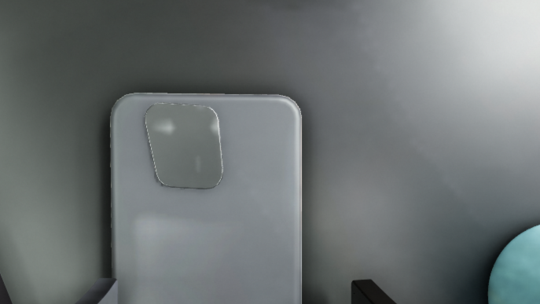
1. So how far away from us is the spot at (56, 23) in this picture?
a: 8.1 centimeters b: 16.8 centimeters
b
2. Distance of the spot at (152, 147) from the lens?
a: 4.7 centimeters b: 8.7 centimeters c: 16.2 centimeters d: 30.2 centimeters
c
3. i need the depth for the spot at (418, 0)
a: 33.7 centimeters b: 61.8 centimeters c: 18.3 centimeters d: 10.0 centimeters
c
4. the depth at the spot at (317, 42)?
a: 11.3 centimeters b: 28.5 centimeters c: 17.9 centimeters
c
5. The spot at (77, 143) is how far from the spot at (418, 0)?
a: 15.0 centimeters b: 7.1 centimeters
a
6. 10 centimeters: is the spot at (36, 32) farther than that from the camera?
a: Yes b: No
a
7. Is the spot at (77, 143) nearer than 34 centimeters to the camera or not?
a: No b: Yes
b
